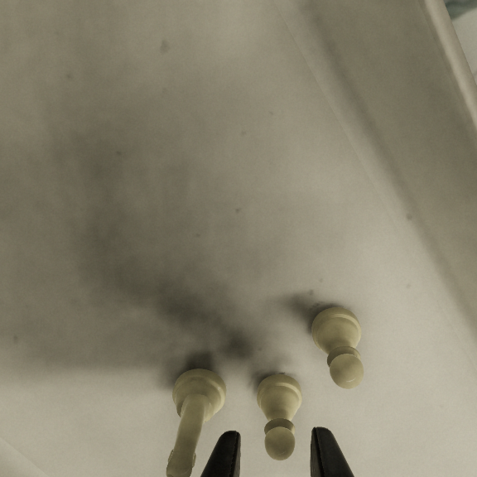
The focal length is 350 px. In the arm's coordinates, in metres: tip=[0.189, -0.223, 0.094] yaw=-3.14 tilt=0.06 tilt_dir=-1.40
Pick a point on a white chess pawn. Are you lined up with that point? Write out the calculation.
White chess pawn: at (281, 401)
Where the gripper would land: (275, 386)
Error right in the picture ≈ 0.002 m
Error up in the picture ≈ -0.002 m
Picture right, in the arm's axes = (cos(yaw), sin(yaw)) = (cos(-3.14), sin(-3.14)) = (-1.000, -0.002)
Picture up, in the arm's axes = (-sin(yaw), cos(yaw)) = (0.002, -1.000)
Move = error right × picture right + error up × picture up = 0.002 × (-1.000, -0.002) + (-0.002) × (0.002, -1.000) = (-0.002, 0.002) m
Goal = tip + move = (0.189, -0.223) + (-0.002, 0.002) = (0.187, -0.221) m
Distance to move = √((-0.002)² + 0.002²) = 0.003 m
Lined up (within 0.02 m)? 0.003 < 0.02, so yes
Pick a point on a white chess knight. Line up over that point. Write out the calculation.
White chess knight: at (195, 403)
Where the gripper would land: (275, 386)
Error right in the picture ≈ -0.023 m
Error up in the picture ≈ 0.003 m
Picture right, in the arm's axes = (cos(yaw), sin(yaw)) = (cos(-3.14), sin(-3.14)) = (-1.000, -0.002)
Picture up, in the arm's axes = (-sin(yaw), cos(yaw)) = (0.002, -1.000)
Move = error right × picture right + error up × picture up = -0.023 × (-1.000, -0.002) + 0.003 × (0.002, -1.000) = (0.023, -0.003) m
Goal = tip + move = (0.189, -0.223) + (0.023, -0.003) = (0.212, -0.226) m
Distance to move = √(0.023² + (-0.003)²) = 0.023 m
Already lined up (within 0.02 m)? 0.023 ≥ 0.02, so no
